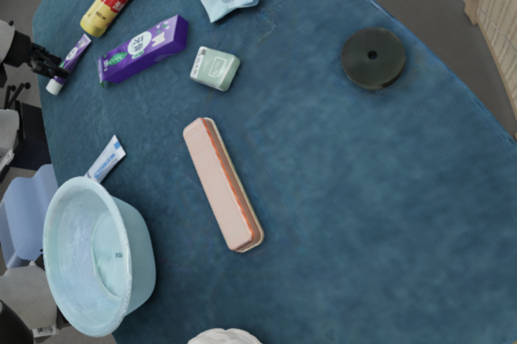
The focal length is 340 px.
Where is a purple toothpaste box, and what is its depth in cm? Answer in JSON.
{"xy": [126, 66], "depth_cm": 54.7}
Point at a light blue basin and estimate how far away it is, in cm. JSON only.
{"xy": [85, 230], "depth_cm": 55.8}
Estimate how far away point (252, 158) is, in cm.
45.6
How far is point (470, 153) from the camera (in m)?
0.345
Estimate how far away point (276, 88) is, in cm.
45.8
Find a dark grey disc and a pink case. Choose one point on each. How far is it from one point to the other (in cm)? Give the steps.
Dark grey disc: pixel (353, 62), depth: about 40.1 cm
Pink case: pixel (228, 209), depth: about 42.8 cm
Offset across the image: about 24.4 cm
Depth offset = 42.8 - 40.1 = 2.7 cm
Total distance = sqrt(offset across the image^2 + depth offset^2) = sqrt(24.4^2 + 2.7^2) = 24.5 cm
